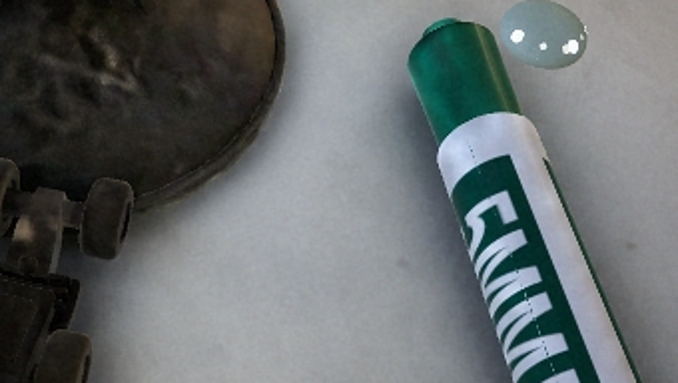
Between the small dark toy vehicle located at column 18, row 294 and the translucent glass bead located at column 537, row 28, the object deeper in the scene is the translucent glass bead.
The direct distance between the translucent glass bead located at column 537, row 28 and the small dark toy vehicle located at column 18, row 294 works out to 0.116 meters.
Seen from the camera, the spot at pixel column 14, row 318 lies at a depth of 0.134 meters.
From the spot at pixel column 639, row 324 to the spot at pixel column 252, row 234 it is 0.067 meters.
